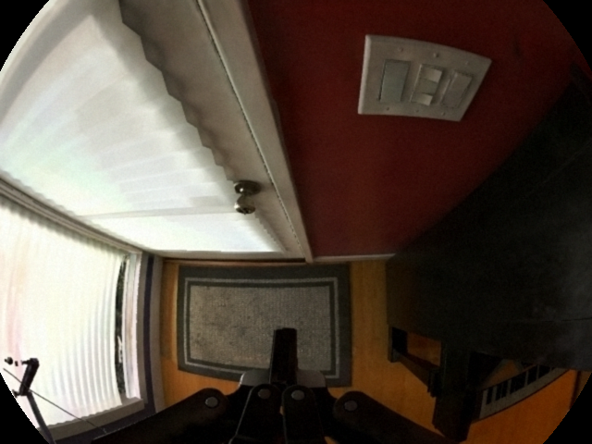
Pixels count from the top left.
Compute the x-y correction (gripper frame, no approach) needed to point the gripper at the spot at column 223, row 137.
left 0.115 m and up 0.136 m

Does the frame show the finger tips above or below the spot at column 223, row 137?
below

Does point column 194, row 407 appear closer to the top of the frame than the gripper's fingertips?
no

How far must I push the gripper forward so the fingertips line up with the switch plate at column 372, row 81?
0.175 m

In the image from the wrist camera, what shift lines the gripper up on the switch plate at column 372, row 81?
right 0.098 m and up 0.194 m

